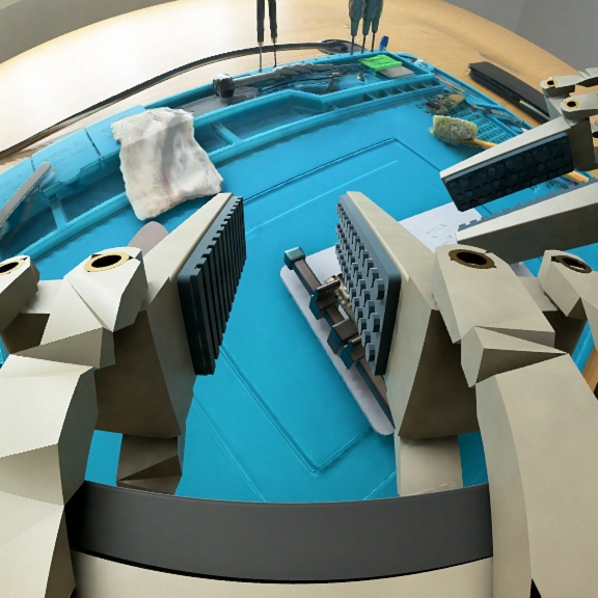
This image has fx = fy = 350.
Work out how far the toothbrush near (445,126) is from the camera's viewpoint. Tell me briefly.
It's roughly 21 cm from the lens.

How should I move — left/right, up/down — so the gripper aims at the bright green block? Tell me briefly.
It needs 8 cm to the right and 9 cm up.

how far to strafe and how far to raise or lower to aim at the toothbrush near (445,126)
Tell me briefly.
You'd go 11 cm to the right and 4 cm up.

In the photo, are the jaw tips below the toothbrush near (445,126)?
Yes.

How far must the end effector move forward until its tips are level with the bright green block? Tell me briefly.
About 25 cm, forward only.

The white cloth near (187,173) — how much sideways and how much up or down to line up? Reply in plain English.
Needs 5 cm to the left and 0 cm up to point at the white cloth.

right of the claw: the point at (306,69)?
yes

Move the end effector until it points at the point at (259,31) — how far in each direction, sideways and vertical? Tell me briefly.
I'd say 2 cm to the left and 10 cm up.

